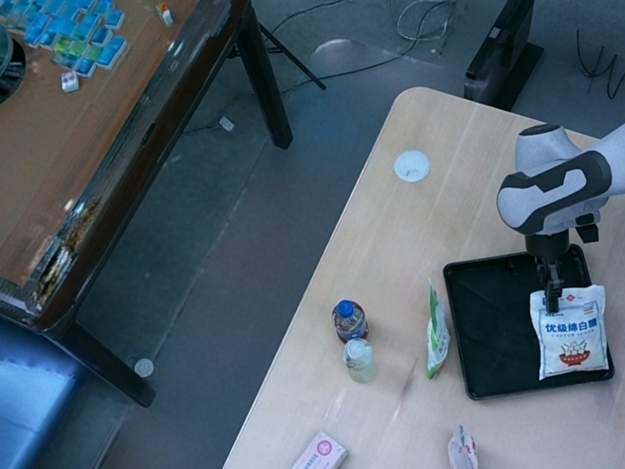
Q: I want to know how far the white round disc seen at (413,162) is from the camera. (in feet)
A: 6.2 feet
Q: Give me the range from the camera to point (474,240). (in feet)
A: 5.9 feet
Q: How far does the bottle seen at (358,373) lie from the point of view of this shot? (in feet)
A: 5.3 feet
